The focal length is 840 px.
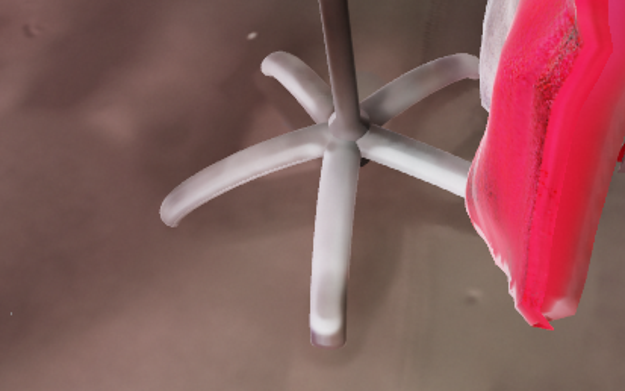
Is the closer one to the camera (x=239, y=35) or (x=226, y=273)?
(x=226, y=273)

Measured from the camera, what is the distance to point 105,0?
1.22 metres

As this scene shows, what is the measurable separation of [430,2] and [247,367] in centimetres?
57.0

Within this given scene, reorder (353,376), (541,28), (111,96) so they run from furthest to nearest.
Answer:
(111,96) → (353,376) → (541,28)

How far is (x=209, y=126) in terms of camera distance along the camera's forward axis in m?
1.04

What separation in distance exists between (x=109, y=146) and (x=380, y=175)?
13.28 inches

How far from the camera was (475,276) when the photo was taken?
2.841 feet

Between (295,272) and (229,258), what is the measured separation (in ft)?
0.25

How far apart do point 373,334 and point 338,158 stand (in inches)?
7.15

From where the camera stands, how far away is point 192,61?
1.12m

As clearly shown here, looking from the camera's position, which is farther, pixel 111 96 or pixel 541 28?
pixel 111 96

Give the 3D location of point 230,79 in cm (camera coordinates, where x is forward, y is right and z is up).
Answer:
(109.1, -10.4, 14.8)

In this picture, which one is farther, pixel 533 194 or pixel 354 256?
pixel 354 256

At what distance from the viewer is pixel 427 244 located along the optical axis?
898 mm

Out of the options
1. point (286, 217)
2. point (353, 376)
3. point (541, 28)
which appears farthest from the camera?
point (286, 217)

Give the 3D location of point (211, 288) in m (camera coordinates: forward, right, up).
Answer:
(0.898, -0.108, -0.099)

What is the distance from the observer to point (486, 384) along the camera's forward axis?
79.2 centimetres

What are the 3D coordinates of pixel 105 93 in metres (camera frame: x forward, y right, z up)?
(1.103, -0.267, 0.131)

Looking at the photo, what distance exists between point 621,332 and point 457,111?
33.5cm

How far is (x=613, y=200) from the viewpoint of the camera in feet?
2.96

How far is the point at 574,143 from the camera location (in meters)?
0.25

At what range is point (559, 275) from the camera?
0.32 metres

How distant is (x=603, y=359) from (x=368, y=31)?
21.04 inches
